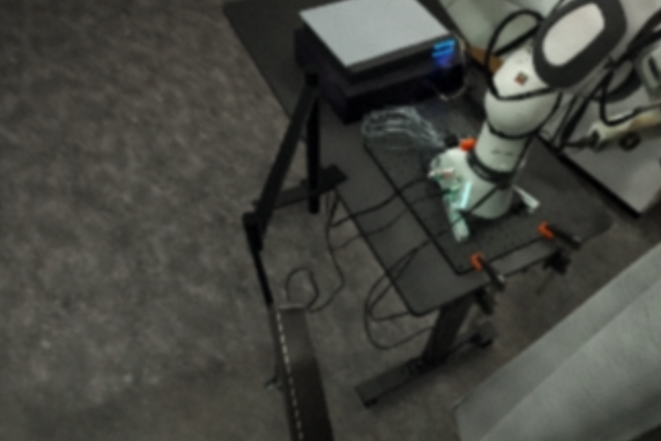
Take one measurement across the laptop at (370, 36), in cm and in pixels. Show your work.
Actual size ≈ 34.9 cm
Edge pixels: (318, 50), (436, 19)
Size in pixels = √((436 - 318)² + (50 - 19)²) = 122 px
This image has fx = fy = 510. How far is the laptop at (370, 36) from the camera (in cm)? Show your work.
Distance from the camera = focal length × actual size / size in pixels = 510 × 34.9 / 122 = 145.9 cm
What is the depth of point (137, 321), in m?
1.95
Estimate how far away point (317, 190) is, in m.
1.23
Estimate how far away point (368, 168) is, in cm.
129.5
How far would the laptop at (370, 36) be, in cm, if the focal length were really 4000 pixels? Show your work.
Distance from the camera = focal length × actual size / size in pixels = 4000 × 34.9 / 122 = 1144.3 cm
